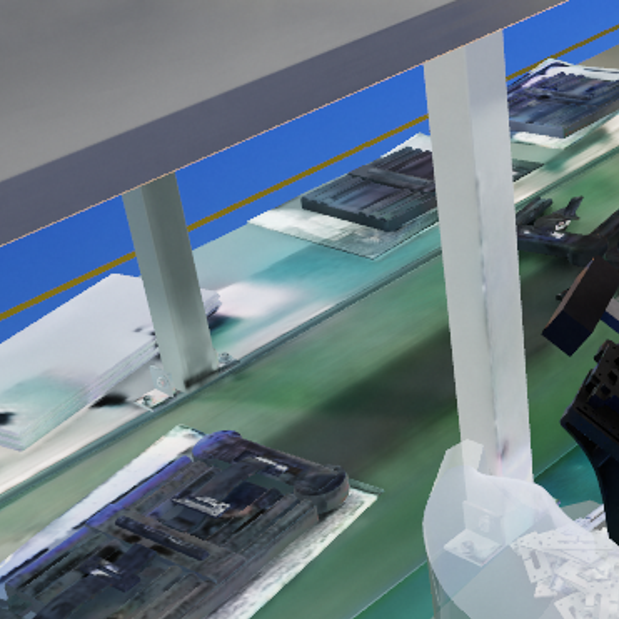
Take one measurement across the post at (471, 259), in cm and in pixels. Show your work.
Real size ≈ 5.6 cm
Edge pixels: (444, 261), (517, 256)
Apparent size = √((517 − 444)² + (261 − 256)²) = 73 px
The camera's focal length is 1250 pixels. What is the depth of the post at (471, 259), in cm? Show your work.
Distance from the camera = focal length × real size / apparent size = 1250 × 5.6 / 73 = 95.9 cm
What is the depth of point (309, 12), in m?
0.81
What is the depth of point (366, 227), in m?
1.69
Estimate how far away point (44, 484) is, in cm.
124.7
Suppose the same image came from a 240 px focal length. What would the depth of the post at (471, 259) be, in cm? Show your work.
Distance from the camera = focal length × real size / apparent size = 240 × 5.6 / 73 = 18.4 cm
